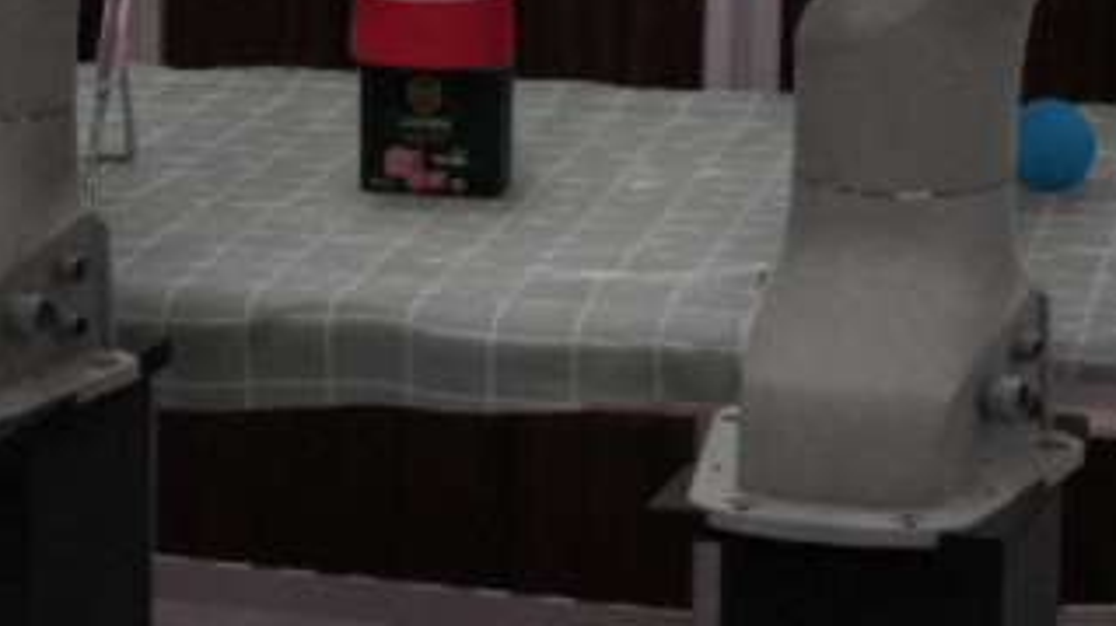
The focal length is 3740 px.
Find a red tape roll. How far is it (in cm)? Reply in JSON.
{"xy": [407, 36], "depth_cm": 233.4}
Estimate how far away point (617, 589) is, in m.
2.91
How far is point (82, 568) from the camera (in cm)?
194.1
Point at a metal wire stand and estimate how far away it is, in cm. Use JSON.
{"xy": [110, 50], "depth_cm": 233.4}
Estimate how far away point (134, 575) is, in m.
2.00
